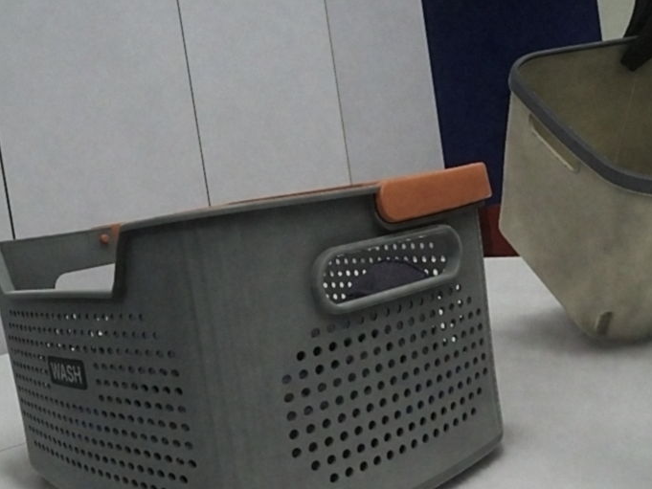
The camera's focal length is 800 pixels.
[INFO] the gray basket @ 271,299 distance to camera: 42 cm
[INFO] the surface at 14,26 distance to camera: 136 cm
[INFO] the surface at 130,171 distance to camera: 150 cm
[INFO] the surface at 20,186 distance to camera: 136 cm
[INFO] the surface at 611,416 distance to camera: 60 cm
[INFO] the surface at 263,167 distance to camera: 171 cm
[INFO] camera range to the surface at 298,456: 43 cm
